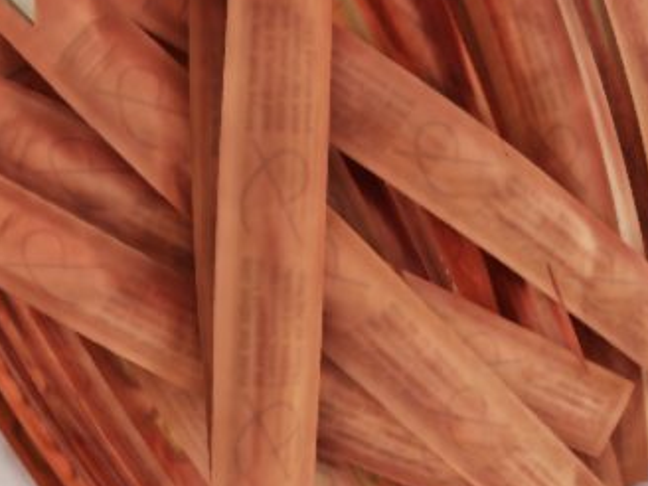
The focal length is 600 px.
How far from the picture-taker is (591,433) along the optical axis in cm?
16.1

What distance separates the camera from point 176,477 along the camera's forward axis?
0.16 m

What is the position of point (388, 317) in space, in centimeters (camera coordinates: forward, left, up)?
(14.1, -1.5, -1.7)

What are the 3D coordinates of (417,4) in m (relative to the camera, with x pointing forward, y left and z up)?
(0.141, -0.024, 0.059)

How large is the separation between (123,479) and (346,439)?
0.219 ft

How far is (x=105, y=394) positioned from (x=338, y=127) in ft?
0.30

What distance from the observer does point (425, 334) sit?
0.14 metres

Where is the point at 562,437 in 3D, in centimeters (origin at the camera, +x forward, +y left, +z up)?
(16.0, -6.9, -5.6)

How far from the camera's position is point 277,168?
0.13 metres

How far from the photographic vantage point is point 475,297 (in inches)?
6.27

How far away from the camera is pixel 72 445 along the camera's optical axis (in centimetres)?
15.5

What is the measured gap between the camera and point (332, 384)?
0.477 feet

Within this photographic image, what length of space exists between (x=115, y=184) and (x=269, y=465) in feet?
0.24

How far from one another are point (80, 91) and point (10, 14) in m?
0.03

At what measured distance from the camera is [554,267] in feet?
0.49

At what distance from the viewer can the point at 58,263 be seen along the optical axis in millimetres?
129

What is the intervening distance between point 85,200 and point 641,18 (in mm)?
160
